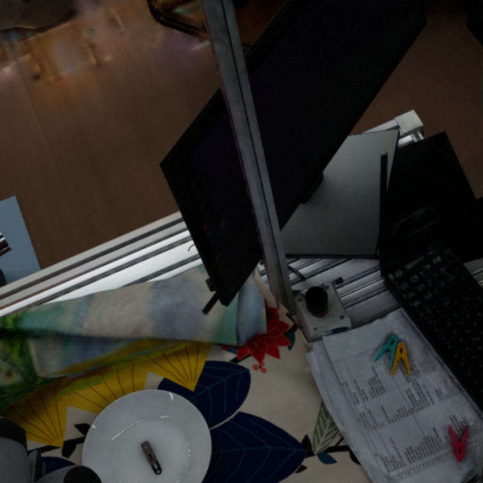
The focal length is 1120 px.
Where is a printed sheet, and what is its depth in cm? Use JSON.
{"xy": [431, 399], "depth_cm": 174.0}
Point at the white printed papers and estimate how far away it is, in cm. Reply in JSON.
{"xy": [316, 365], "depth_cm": 175.5}
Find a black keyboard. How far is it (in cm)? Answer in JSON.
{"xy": [460, 344], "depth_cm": 176.5}
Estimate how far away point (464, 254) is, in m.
1.866
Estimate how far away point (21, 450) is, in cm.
148.4
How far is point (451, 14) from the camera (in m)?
3.074
